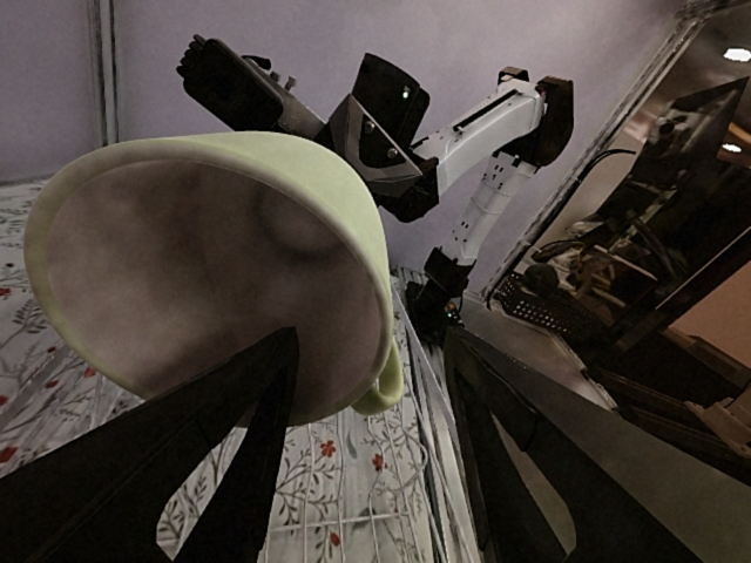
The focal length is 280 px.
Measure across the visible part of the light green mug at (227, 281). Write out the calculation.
True size ≈ 8.0 cm
Edge pixels: (39, 306), (388, 260)
Size in the image = sqrt((388 - 39)^2 + (306 - 260)^2) = 352 px
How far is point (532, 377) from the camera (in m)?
0.057
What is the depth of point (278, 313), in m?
0.130
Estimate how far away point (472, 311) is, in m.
0.745
